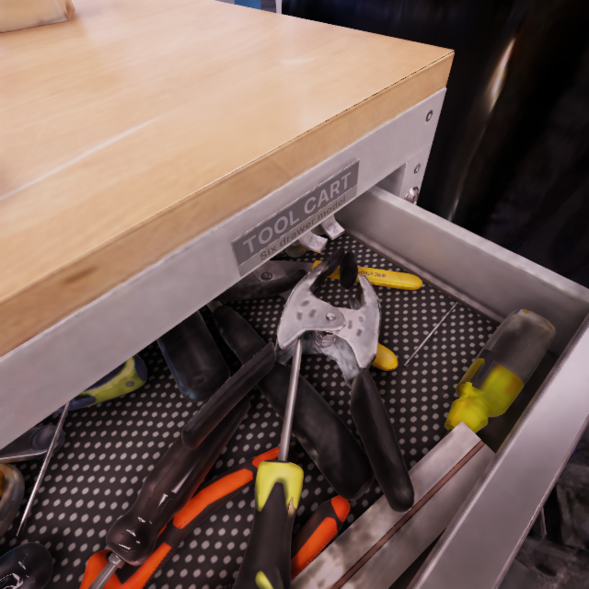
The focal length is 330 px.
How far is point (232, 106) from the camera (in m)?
0.177
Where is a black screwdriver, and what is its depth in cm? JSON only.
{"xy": [135, 548], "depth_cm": 13.5}
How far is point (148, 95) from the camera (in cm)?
19.4
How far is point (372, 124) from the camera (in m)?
0.184
